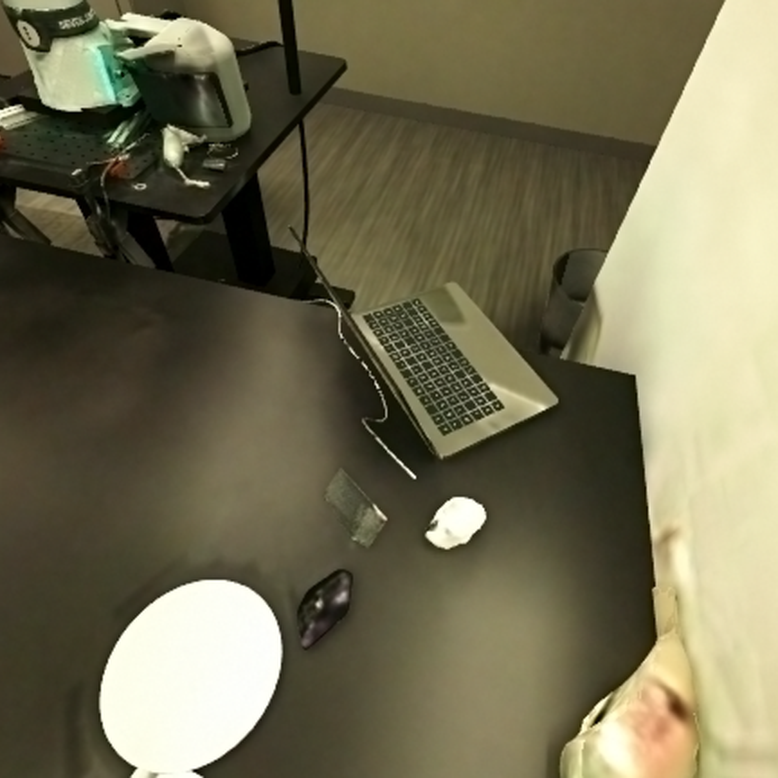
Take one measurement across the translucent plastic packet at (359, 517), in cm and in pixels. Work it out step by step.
True span ≈ 9.1 cm
Edges: (329, 485), (376, 536)
Apparent span = √((376 - 329)² + (536 - 485)²) = 69 px
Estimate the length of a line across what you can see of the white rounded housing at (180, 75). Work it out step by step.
True span ≈ 17.0 cm
Edges: (138, 88), (237, 60)
Apparent span = √((237 - 138)² + (88 - 60)²) = 103 px
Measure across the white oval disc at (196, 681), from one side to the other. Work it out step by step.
True span ≈ 17.0 cm
Edges: (134, 619), (248, 733)
Apparent span = √((248 - 134)² + (733 - 619)²) = 161 px
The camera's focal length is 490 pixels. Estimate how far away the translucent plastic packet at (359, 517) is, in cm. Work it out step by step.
Distance = focal length × true span / apparent span = 490 × 9.1 / 69 = 64.6 cm
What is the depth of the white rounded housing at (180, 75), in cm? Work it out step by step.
Distance = focal length × true span / apparent span = 490 × 17.0 / 103 = 80.9 cm
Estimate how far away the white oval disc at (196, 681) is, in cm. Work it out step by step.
Distance = focal length × true span / apparent span = 490 × 17.0 / 161 = 51.7 cm
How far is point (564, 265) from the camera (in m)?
1.70
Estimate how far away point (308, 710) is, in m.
0.48
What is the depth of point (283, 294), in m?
1.62
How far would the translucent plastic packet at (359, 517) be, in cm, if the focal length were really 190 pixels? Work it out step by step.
Distance = focal length × true span / apparent span = 190 × 9.1 / 69 = 25.1 cm
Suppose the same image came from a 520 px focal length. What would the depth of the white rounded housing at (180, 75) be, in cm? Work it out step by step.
Distance = focal length × true span / apparent span = 520 × 17.0 / 103 = 85.8 cm
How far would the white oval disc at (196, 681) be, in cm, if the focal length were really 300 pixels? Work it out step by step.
Distance = focal length × true span / apparent span = 300 × 17.0 / 161 = 31.7 cm
